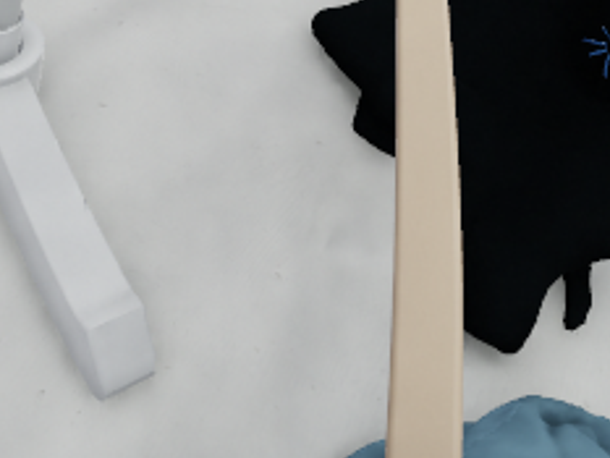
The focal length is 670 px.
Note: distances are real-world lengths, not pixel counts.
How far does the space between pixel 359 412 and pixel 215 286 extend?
0.301ft

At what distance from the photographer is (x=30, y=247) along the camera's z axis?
0.285 m

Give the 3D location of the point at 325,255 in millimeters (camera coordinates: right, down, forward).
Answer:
(11, 14, 358)

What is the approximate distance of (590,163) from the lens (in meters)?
0.374

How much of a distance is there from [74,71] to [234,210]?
12.8 centimetres

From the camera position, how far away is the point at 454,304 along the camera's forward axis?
99mm

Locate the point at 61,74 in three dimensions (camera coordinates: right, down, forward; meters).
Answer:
(-0.141, -0.090, 0.364)

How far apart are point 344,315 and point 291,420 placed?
0.067 m

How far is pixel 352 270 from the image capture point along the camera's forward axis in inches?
14.12

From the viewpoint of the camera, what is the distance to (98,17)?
401 millimetres

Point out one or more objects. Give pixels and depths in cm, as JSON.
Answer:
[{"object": "clothes rack", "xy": [27, 181], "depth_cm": 28.9}, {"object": "beige hanger", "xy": [420, 249], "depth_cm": 10.5}]

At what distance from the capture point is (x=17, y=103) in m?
0.311

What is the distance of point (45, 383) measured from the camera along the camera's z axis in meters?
0.265

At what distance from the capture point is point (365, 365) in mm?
327
